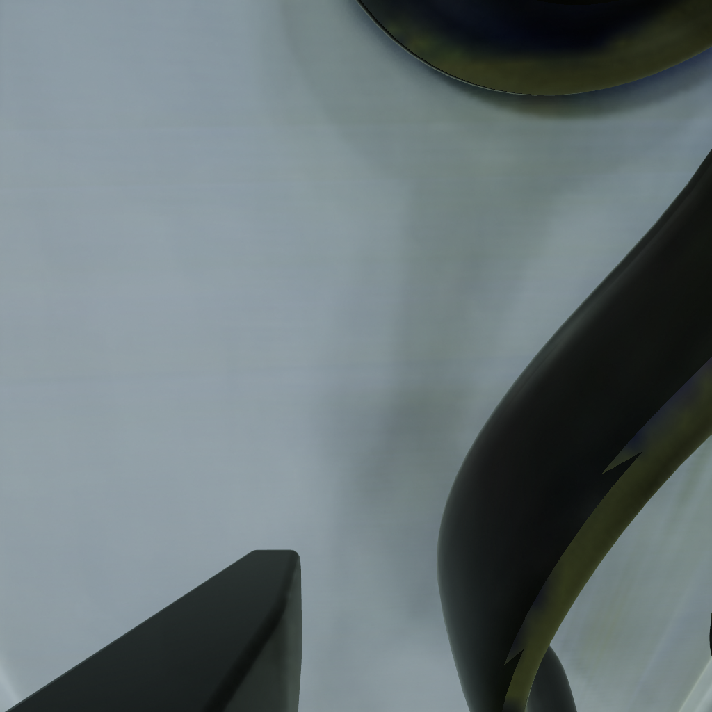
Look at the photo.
Question: How much should the claw move across and up or down to aim at the spot at <222, 369>?
Answer: 3.4 cm left; 0.9 cm up.

Question: How far must the arm move sideways so the gripper is aligned with the spot at <688, 529>?
Answer: 5.7 cm right.

Question: The spot at <471, 52> is the target. How far do I shift sideways and vertically to align?
Answer: 0.0 cm left; 5.2 cm up.

Question: Project the fingertip-to-spot at <471, 52> vector onto the approach axis: how long is it?
Answer: 3.0 cm.

Question: How much does the wrist need to advance for the fingertips to be even with the spot at <688, 529>?
Answer: 8.9 cm.

